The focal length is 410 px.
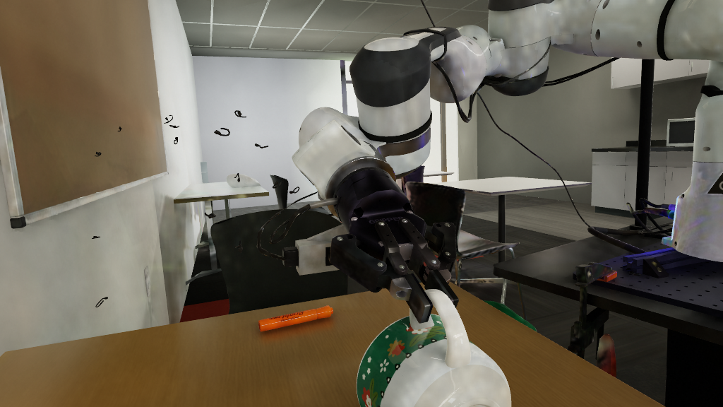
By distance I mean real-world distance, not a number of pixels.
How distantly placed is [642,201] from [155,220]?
1986mm

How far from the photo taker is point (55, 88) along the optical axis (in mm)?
882

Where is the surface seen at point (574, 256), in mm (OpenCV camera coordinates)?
(426, 107, 814)

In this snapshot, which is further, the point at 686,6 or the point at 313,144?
the point at 686,6

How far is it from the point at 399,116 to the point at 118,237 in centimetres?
118.5

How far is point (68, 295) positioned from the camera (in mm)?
873

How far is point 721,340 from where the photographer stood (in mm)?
483

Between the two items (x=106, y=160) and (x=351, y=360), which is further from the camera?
(x=106, y=160)

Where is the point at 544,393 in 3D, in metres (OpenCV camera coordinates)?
(0.207, 0.215, 0.459)

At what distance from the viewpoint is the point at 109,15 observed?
4.683 feet

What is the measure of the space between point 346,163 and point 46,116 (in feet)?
2.42

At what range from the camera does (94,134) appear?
1124mm

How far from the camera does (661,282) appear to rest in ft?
2.05

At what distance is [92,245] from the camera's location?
3.474 ft

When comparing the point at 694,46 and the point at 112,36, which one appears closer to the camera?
the point at 694,46

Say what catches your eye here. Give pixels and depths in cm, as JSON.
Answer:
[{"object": "orange highlighter", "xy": [296, 319], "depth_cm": 66.0}, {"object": "cord", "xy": [595, 231], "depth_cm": 87.9}]

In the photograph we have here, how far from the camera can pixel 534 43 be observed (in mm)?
729

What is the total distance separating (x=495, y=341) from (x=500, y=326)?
0.05 metres
